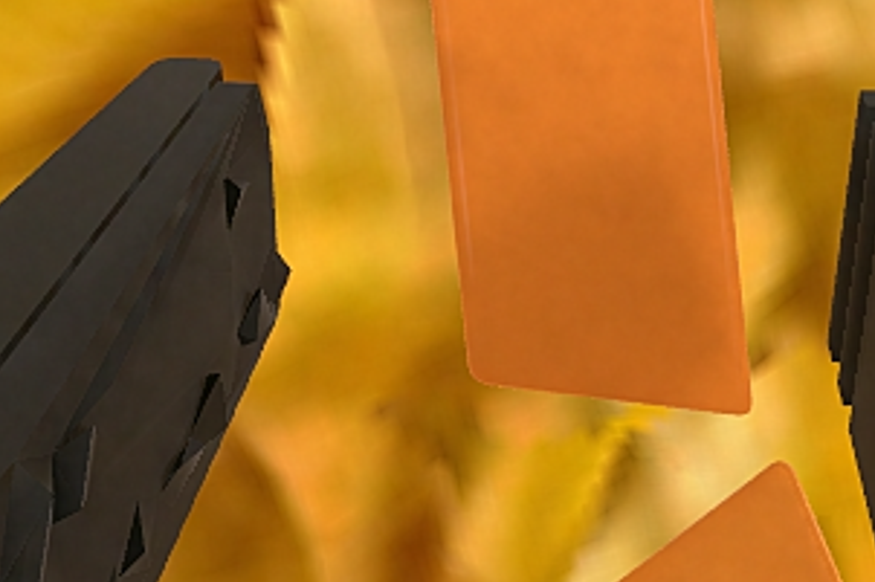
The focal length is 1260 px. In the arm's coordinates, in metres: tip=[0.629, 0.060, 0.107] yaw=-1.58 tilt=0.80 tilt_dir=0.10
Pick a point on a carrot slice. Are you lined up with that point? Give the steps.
Carrot slice: pixel (583, 282)
Where the gripper would land, going straight down: (603, 281)
Error right in the image ≈ -0.001 m
Error up in the image ≈ 0.000 m
Image right, in the arm's axes = (cos(yaw), sin(yaw)) = (cos(-1.58), sin(-1.58)) = (-0.009, -1.000)
Image up, in the arm's axes = (-sin(yaw), cos(yaw)) = (1.000, -0.009)
Move = error right · image right + error up · image up = -0.001 · (-0.009, -1.000) + 0.000 · (1.000, -0.009) = (0.000, 0.001) m
Goal = tip + move = (0.629, 0.060) + (0.000, 0.001) = (0.629, 0.061) m
Distance to move = √(0.000² + 0.001²) = 0.001 m
Lined up (within 0.02 m)? 0.001 < 0.02, so yes
